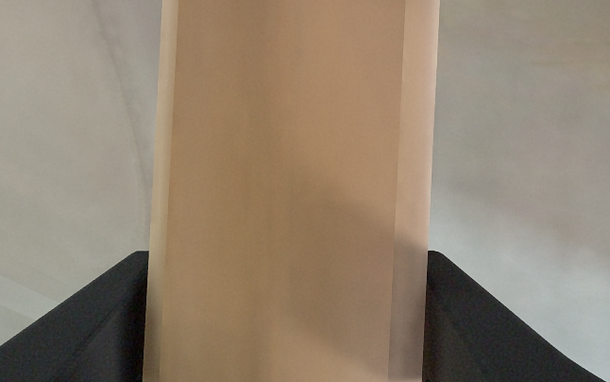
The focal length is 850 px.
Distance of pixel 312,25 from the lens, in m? ~0.076 meters
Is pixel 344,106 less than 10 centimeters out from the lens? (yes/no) yes
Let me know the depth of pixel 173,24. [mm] ~82 millimeters
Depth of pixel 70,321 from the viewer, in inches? ~2.8 inches
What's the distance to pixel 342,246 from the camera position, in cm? ~7.5 centimeters
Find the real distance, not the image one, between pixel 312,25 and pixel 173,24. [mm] ~15 millimeters
